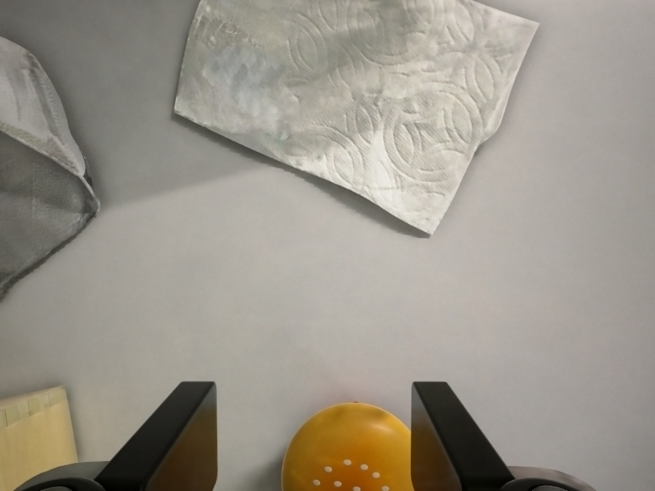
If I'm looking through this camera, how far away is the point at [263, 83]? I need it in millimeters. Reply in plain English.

From where the picture was taken, the point at [263, 83] is about 265mm away.

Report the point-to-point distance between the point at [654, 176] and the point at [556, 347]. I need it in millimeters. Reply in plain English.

A string stretched from the point at [654, 176] to the point at [556, 347] would measure 116mm.

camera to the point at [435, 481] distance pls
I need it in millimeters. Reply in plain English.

Relative to the camera, the point at [435, 481] sits at a depth of 71mm.

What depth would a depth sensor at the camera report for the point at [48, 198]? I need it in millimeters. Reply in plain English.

The z-distance from the camera to the point at [48, 198] is 263mm.

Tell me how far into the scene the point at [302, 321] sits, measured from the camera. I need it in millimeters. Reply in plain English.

Relative to the camera, the point at [302, 321] sits at a depth of 257mm.

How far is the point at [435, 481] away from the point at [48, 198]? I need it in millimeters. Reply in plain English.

distance from the point at [435, 481] to the point at [48, 198] is roughly 275mm

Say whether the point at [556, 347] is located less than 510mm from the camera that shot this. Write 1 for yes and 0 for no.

1

